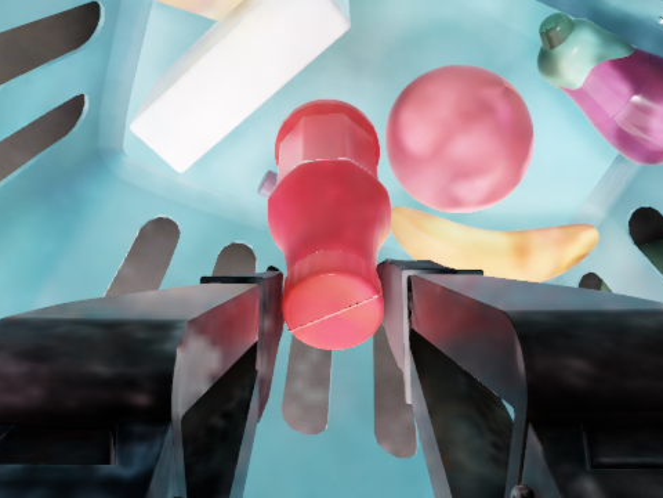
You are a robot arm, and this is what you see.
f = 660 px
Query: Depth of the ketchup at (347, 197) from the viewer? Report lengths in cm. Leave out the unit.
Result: 14.4
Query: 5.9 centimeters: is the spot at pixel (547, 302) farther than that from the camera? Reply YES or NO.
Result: YES
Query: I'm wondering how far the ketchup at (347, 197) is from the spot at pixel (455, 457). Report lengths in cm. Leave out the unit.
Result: 6.4
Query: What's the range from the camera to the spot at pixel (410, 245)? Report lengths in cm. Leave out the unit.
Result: 23.4
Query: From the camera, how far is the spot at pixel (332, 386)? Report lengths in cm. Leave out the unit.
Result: 21.1
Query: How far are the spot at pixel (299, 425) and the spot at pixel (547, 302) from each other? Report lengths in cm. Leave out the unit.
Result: 25.7
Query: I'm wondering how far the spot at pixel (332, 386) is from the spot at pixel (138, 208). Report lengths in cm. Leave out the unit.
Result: 9.0
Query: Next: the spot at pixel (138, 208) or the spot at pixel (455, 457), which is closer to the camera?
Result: spot at pixel (455, 457)
